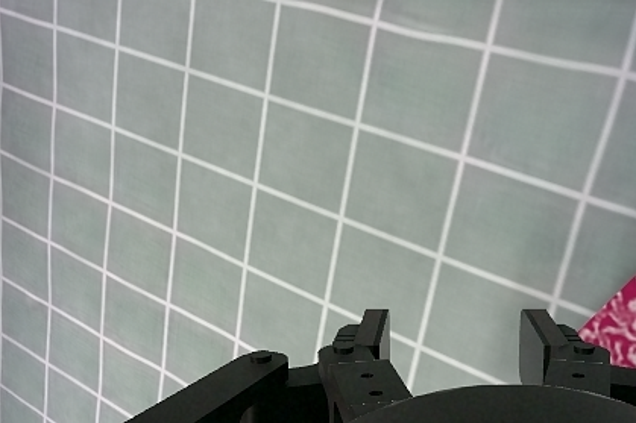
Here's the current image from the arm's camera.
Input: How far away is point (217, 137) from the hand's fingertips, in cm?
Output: Estimated at 17.1 centimetres.
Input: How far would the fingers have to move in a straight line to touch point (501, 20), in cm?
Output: Around 11.4 centimetres to point (501, 20).
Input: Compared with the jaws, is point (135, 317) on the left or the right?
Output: Hmm, left.
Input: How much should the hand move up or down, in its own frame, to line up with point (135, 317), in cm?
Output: The gripper should go 3.8 centimetres down.
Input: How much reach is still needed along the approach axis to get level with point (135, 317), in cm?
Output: About 16.2 centimetres along the axis.
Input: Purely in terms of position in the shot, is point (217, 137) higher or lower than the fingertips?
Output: Point (217, 137) is higher in the shot.
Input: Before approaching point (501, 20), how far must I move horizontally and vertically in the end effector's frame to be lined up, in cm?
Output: Move 1.7 centimetres right and 9.7 centimetres up.
